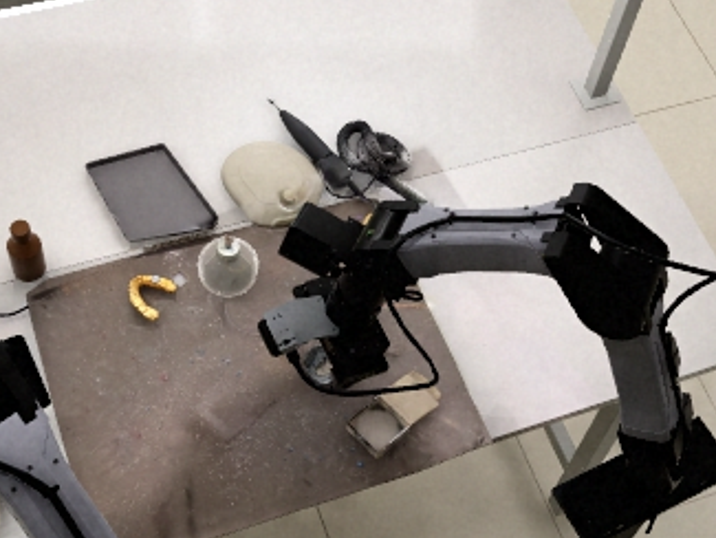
Looking at the picture, what's the actual width of the dark tray seen at (133, 201), in m?
Answer:
~0.11 m.
What depth would a depth sensor at the camera report for the dark tray seen at (133, 201), in m?
Answer:
~1.67 m.
